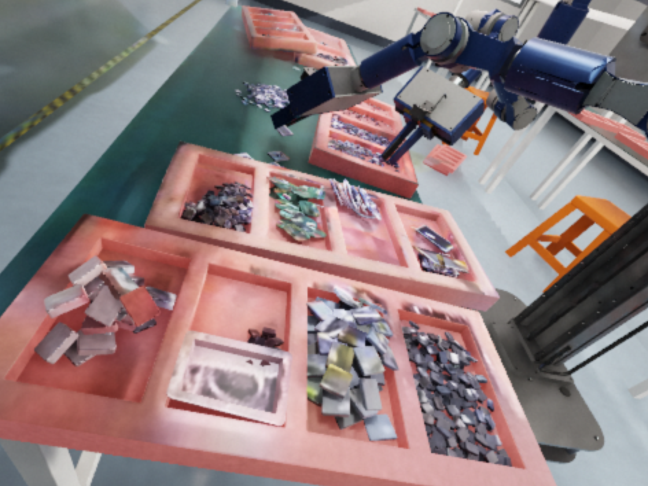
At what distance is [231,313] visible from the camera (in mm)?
358

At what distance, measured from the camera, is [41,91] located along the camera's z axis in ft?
6.276

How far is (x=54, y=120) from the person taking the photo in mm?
1751

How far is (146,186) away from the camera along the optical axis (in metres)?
0.497

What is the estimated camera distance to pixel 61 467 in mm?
425

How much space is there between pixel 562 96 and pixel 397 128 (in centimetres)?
53.6

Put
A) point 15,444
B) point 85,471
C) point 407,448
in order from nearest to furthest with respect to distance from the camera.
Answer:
point 407,448 → point 15,444 → point 85,471

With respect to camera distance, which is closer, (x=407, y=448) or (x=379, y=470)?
(x=379, y=470)

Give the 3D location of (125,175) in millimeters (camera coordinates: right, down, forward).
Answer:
(-285, -97, 499)

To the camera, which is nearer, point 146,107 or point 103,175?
point 103,175

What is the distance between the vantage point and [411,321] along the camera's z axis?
43.2 cm

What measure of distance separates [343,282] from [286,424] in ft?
0.640

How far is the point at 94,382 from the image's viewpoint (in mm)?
257

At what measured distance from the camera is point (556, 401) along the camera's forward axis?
952mm

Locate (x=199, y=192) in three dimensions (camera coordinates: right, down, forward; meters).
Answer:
(-0.176, -0.069, 0.498)

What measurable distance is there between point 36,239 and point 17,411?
21.7cm

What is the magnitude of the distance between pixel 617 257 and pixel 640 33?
1.500 feet
